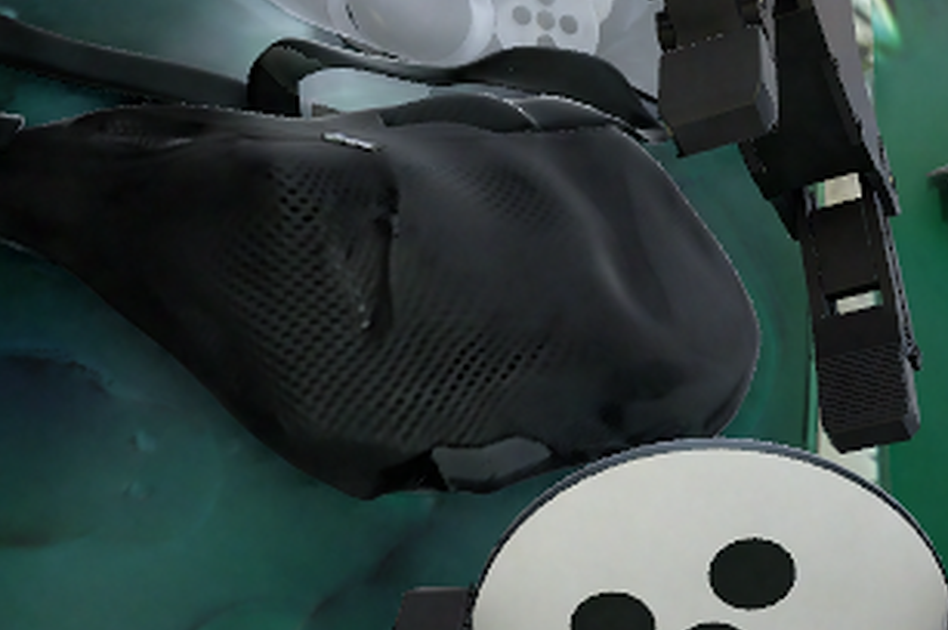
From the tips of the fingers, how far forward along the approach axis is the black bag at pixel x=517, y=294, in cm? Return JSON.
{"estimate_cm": 26.5}

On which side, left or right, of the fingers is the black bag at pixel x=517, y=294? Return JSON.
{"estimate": "left"}

